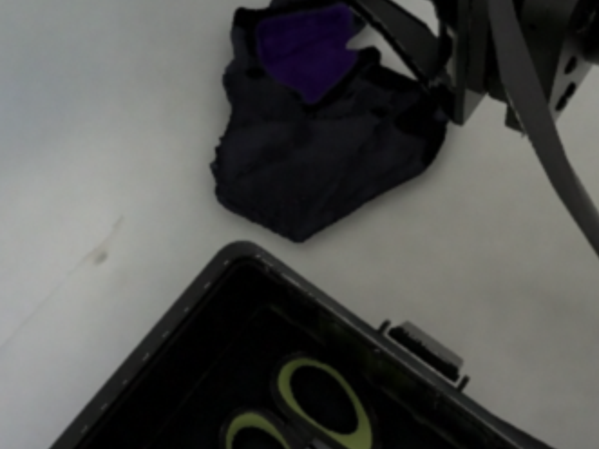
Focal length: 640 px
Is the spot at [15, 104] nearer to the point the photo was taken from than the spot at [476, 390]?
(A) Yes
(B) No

(B) No

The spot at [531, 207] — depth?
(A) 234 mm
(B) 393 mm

(B) 393 mm

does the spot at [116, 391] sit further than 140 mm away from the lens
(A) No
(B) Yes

(B) Yes

